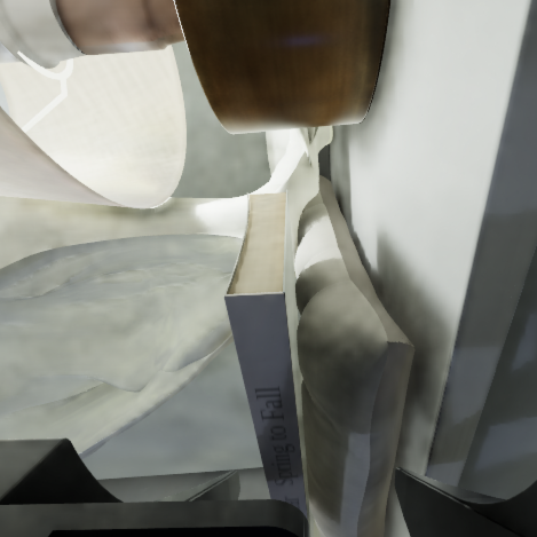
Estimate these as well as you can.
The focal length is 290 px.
Q1. Could you work out the full three-part move from my fingertips to the spot at (133, 175)? Use a full sentence.
A1. The displacement from the fingertips to the spot at (133, 175) in the end-effector frame is 188 mm to the left, 147 mm up and 214 mm forward.

Q2. I need to point straight at the spot at (522, 402). How much left/right, how much up/down? Use a full sentence.
A2. To center the spot at (522, 402) on the tool axis, the gripper moves 106 mm to the right and 28 mm up.

Q3. What advance is still needed to bring the fingertips level with the spot at (522, 402)? Use a full sentence.
A3. Along the tool axis, the spot at (522, 402) sits beyond the tool tip by 18 mm.

